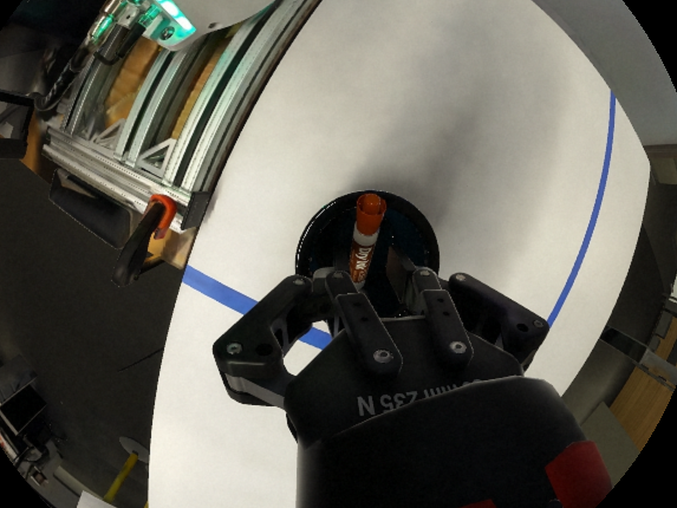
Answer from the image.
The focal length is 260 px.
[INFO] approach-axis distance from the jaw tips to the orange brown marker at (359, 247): 1.4 cm
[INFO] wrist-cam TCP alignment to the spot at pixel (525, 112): 23.6 cm right; 13.6 cm up
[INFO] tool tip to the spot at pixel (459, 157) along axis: 11.1 cm
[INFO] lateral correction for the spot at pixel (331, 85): left
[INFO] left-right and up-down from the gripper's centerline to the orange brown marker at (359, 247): 0.2 cm left; 0.2 cm up
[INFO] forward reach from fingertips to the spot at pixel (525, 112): 12.7 cm
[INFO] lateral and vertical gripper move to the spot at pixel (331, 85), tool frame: 1.7 cm left; 13.2 cm up
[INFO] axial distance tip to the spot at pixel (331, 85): 12.6 cm
